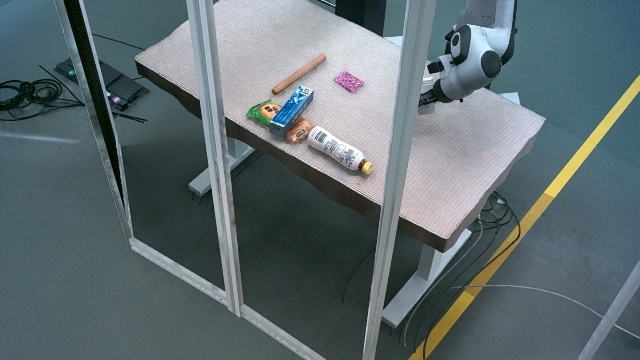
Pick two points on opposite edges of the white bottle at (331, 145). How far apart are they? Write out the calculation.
True span ≈ 19.1 cm
Endpoints: (310, 133), (363, 164)
Span in pixels = √((363 - 310)² + (164 - 133)²) = 61 px
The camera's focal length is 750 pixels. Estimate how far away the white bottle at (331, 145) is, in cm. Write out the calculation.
Distance from the camera = focal length · true span / span in pixels = 750 · 19.1 / 61 = 234.8 cm
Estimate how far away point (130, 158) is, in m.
3.119
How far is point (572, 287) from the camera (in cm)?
276.4
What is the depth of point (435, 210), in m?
2.132
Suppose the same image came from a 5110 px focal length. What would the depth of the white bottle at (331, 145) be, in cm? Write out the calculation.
Distance from the camera = focal length · true span / span in pixels = 5110 · 19.1 / 61 = 1600.0 cm
